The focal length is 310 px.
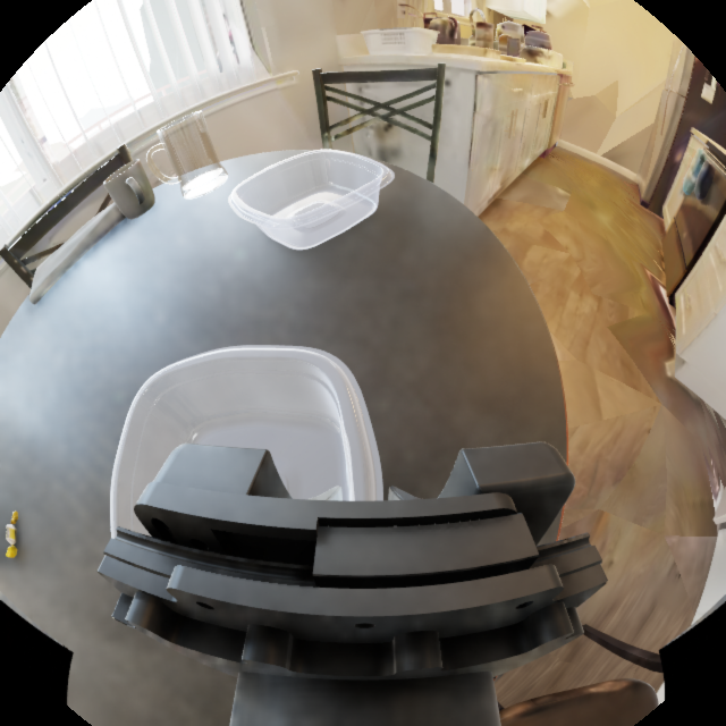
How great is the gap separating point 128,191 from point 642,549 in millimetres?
1726

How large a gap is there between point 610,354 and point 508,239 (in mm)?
783

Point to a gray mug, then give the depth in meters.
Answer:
(123, 188), 0.410 meters

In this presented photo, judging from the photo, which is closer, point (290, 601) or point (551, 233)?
point (290, 601)

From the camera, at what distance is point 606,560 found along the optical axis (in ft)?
2.10

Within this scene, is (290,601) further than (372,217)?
No

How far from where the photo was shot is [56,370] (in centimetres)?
28.4

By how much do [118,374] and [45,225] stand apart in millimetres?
760

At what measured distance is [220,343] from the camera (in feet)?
0.88

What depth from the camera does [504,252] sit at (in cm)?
29.7

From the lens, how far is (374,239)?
1.059 ft

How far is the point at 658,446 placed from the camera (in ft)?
2.60

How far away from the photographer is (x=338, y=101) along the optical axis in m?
0.85

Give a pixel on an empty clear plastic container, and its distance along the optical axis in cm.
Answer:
[320, 209], 27.4 cm

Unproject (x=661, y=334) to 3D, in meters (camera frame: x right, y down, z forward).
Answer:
(1.487, -0.144, 1.041)

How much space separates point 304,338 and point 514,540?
9.47 inches

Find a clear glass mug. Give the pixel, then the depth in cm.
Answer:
(185,150), 38.5 cm

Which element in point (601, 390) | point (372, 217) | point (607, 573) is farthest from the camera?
point (601, 390)

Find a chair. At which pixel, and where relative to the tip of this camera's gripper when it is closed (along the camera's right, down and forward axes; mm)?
[321,98], offset (-147, -999, 660)

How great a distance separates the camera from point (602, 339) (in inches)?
41.90

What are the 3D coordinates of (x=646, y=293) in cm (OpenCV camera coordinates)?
(155.0, -38.2, 118.1)
